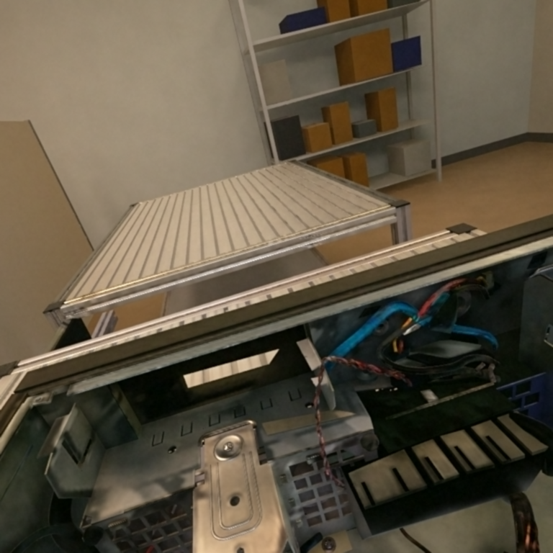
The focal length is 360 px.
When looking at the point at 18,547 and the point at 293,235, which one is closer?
the point at 18,547

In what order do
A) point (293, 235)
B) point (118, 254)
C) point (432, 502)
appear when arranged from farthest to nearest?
1. point (118, 254)
2. point (293, 235)
3. point (432, 502)

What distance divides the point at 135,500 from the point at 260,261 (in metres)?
0.68

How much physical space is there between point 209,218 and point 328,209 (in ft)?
1.47

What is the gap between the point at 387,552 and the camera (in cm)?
24.6

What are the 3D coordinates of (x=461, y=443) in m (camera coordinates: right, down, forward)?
(0.118, 0.107, 0.228)

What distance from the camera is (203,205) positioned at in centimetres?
145.4

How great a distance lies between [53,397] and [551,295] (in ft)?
1.07

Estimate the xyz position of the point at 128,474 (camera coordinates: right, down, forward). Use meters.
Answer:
(-0.099, 0.133, 0.240)

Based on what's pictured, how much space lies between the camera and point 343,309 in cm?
23.6

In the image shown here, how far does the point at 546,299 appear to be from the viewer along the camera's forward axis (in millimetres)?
223

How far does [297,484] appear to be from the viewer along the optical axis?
245mm

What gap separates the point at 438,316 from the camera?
24.9 centimetres

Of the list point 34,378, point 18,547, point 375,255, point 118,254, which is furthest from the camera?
point 118,254

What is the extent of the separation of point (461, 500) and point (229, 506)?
0.14 meters

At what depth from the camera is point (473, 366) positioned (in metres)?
0.25

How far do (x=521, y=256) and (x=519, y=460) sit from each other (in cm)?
13.2

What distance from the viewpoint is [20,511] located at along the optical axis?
0.674 ft

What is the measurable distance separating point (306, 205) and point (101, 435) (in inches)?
36.67

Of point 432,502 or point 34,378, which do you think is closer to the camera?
point 432,502

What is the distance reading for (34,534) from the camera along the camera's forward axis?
0.20m

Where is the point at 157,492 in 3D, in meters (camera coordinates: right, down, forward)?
(-0.074, 0.134, 0.222)
